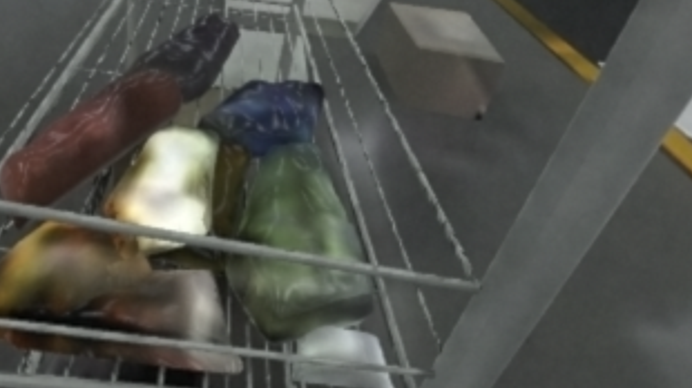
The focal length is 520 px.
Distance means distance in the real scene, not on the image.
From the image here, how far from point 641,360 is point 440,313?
0.981ft

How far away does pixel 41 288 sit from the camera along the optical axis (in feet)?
0.673

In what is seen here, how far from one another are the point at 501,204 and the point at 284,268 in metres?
1.004

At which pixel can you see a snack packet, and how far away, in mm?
[103,141], 319 mm

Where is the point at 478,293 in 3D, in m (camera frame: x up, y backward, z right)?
(-0.037, -0.220, 0.044)

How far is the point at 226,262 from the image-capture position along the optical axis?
0.939ft

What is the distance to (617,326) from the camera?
99.3cm

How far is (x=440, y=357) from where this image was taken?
0.796ft

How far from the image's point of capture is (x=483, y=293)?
217 mm

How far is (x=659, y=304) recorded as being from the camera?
1071mm

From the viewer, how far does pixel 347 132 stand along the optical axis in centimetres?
131.9

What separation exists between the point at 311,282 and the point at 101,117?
7.35 inches

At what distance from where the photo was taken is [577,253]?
19.4cm

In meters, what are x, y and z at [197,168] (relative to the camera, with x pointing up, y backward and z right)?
(0.014, -0.268, -0.085)
